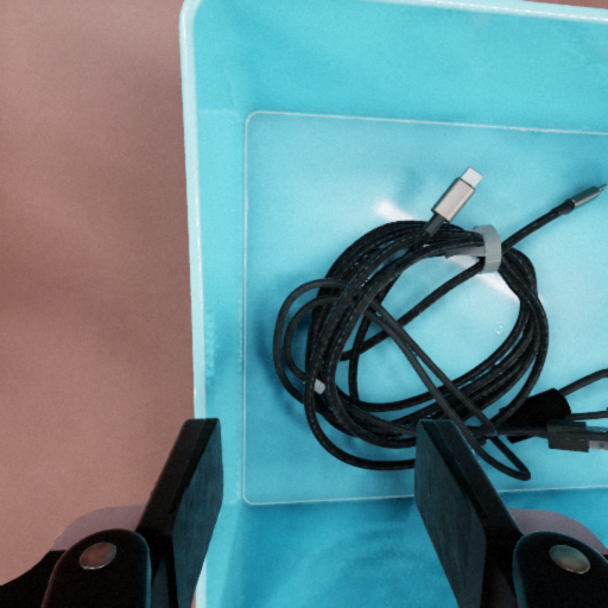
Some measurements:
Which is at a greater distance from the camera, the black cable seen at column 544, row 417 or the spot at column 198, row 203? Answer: the black cable seen at column 544, row 417
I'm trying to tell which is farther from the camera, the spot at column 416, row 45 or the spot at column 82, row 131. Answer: the spot at column 82, row 131
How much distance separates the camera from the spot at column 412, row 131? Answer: roughly 21.8 cm
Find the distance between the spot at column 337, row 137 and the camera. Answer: roughly 21.4 cm
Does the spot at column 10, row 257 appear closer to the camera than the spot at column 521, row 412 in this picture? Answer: yep
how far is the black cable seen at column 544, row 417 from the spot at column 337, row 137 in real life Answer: roughly 19.6 cm
